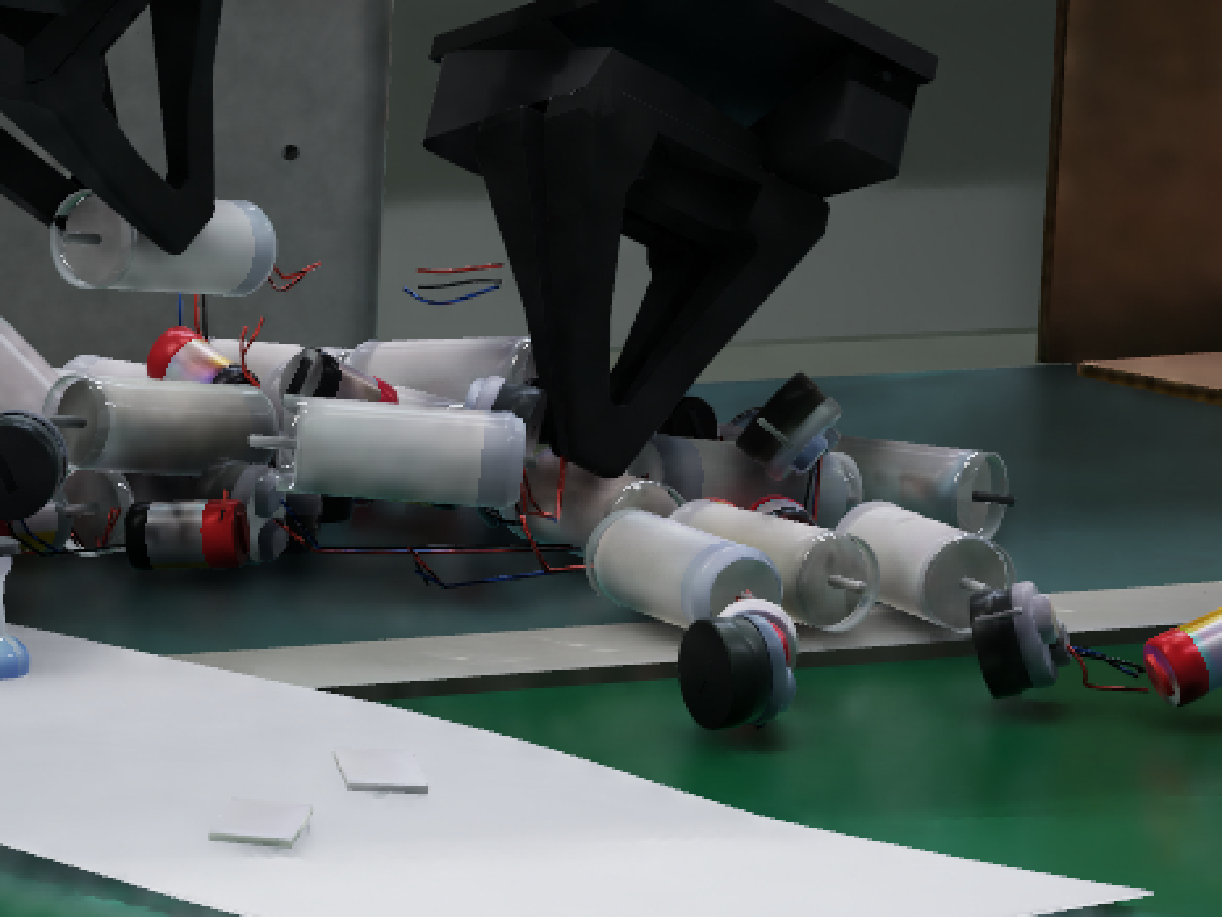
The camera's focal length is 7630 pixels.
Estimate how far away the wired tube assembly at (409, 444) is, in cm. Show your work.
Actual span: about 2.1 cm
Edge pixels: (401, 501), (415, 404)
Apparent span = sqrt((415 - 401)^2 + (501 - 404)^2) = 98 px
Distance from the camera = focal length * actual span / apparent span = 7630 * 2.1 / 98 = 163.5 cm
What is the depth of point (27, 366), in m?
1.680
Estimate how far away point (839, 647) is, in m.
1.573
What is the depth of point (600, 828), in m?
1.383
